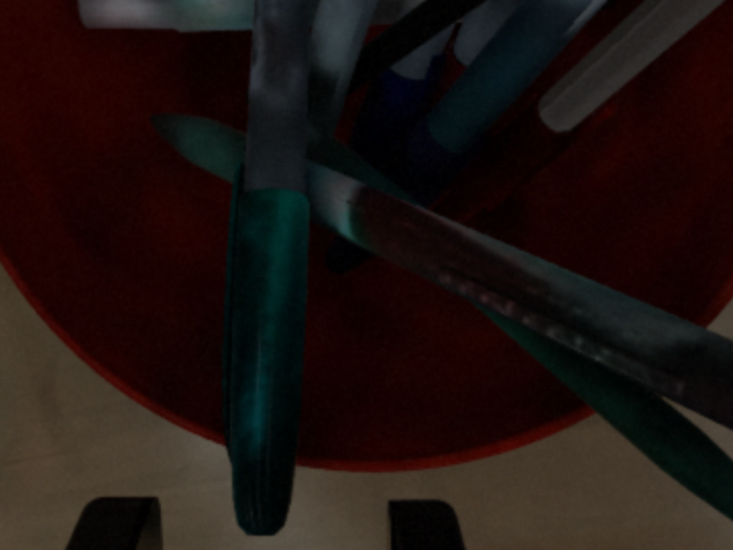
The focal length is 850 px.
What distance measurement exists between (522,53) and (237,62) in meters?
0.092

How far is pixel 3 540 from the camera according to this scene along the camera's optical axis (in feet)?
0.826

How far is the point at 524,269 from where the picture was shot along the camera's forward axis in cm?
12.6

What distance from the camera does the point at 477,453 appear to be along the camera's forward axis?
136 mm

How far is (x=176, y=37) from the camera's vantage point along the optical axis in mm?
201

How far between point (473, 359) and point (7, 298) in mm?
140

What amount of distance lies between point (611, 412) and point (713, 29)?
7.5cm

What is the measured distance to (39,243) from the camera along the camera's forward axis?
0.492 ft

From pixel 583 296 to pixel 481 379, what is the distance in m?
0.040

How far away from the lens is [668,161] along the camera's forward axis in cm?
16.4

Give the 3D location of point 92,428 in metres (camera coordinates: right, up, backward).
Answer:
(-0.076, -0.042, -0.240)

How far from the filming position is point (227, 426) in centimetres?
13.6

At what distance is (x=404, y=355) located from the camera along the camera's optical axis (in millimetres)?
174

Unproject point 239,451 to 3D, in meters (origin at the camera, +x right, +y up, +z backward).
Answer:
(-0.019, -0.026, -0.132)

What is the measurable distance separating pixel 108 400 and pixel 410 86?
0.423ft

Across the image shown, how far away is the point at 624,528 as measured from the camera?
220 mm

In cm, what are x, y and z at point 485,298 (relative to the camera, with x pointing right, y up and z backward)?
(1.7, -0.3, -12.7)
